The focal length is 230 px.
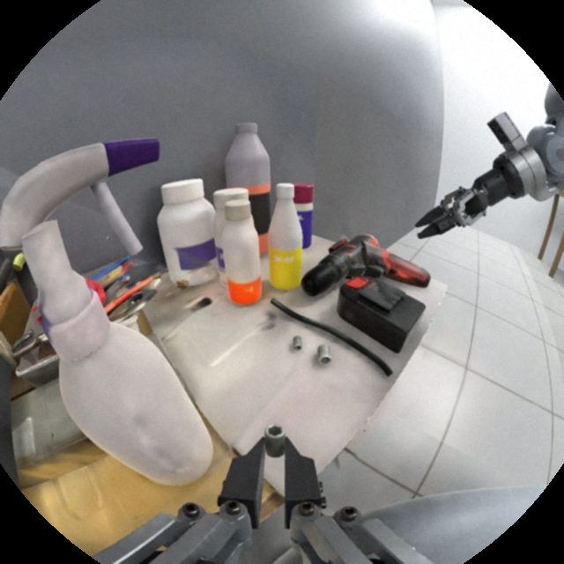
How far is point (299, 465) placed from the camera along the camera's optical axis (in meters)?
0.075

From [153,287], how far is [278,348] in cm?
16.0

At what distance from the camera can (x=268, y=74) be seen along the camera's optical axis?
1.191 ft

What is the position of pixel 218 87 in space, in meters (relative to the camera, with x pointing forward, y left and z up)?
(0.315, 0.120, 0.366)

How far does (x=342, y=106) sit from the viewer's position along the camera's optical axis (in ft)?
1.828

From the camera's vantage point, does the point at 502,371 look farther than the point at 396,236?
No

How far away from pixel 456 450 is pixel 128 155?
2.228 ft

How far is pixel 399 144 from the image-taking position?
3.072 ft

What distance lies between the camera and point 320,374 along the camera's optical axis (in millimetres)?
218

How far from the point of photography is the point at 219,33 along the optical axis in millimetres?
247

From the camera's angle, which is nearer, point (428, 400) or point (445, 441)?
point (445, 441)

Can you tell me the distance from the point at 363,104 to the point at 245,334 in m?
0.855

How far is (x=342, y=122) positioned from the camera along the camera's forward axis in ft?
1.930

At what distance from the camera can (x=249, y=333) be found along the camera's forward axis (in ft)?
0.891

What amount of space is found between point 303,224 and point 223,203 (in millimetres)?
200

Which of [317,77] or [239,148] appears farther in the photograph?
[317,77]

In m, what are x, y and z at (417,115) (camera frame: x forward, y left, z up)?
(1.012, -0.856, 1.056)
